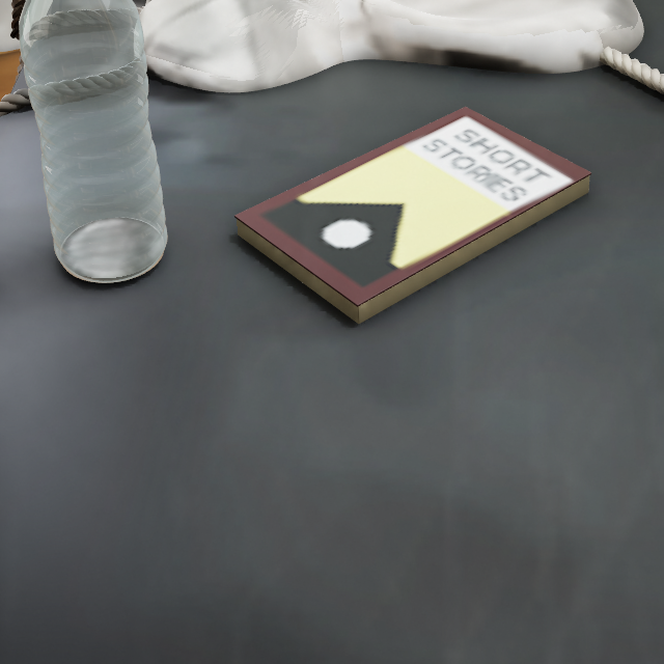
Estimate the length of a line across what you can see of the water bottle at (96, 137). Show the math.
True span ≈ 5.8 cm
Endpoints: (40, 144), (151, 131)
Span in the image = √((151 - 40)² + (144 - 131)²) = 112 px
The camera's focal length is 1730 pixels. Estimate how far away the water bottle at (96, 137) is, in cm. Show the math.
Depth = focal length × true span / span in the image = 1730 × 5.8 / 112 = 89.6 cm
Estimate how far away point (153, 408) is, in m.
0.869
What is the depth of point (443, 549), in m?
0.786
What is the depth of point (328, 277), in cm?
92.4
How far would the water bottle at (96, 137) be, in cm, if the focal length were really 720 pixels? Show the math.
Depth = focal length × true span / span in the image = 720 × 5.8 / 112 = 37.3 cm
